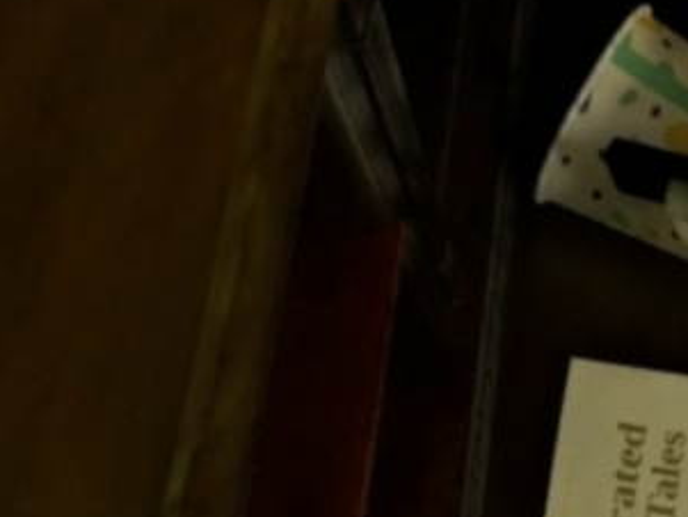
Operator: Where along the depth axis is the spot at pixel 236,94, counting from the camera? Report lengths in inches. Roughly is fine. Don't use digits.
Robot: five inches
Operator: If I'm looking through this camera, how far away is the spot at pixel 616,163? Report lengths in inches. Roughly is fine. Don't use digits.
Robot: ten inches
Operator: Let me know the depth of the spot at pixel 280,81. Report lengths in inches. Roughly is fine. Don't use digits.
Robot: five inches
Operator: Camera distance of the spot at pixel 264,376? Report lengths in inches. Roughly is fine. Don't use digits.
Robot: five inches
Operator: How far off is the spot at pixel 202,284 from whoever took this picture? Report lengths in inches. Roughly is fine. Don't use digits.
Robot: five inches
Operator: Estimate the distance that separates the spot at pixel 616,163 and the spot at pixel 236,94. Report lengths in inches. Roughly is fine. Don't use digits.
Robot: seven inches
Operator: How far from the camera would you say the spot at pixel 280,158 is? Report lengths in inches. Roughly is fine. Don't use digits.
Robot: five inches
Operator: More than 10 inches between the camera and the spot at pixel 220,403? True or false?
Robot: false
